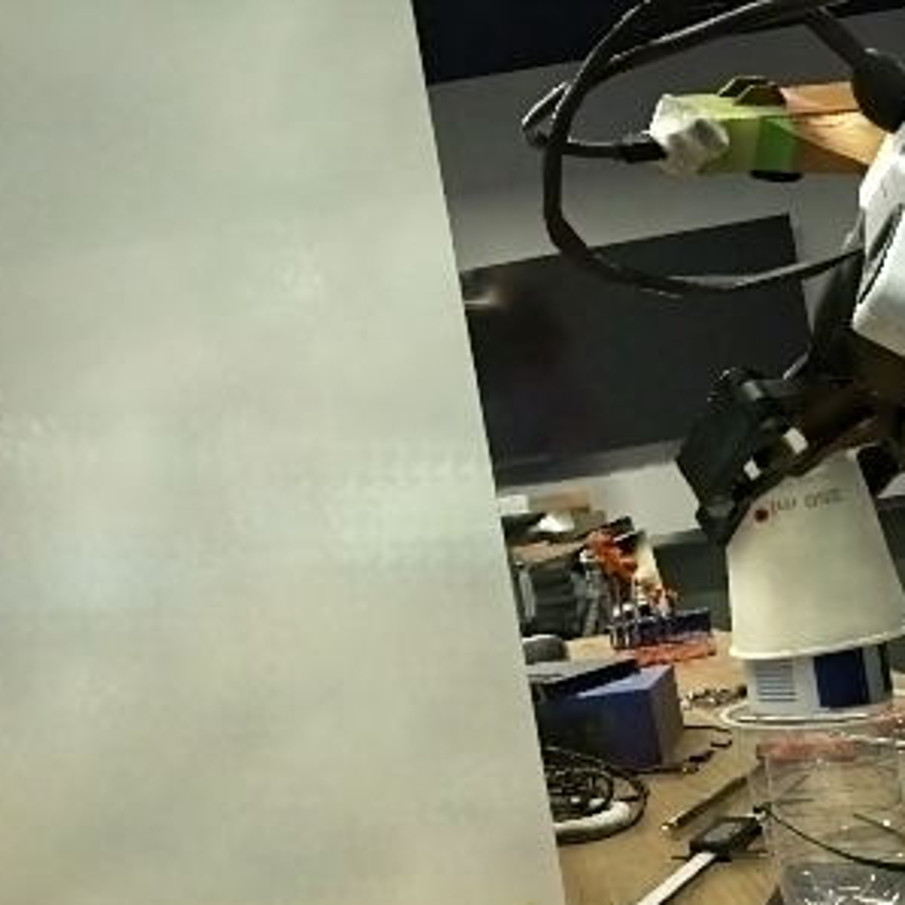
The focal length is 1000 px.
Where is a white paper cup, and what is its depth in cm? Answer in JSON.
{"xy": [803, 593], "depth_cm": 44.2}
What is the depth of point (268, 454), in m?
0.489
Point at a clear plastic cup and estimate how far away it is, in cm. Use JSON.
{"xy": [864, 778], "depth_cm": 43.5}
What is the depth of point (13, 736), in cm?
48.5
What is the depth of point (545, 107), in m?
0.320
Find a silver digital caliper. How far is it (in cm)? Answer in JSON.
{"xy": [724, 848], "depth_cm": 68.9}
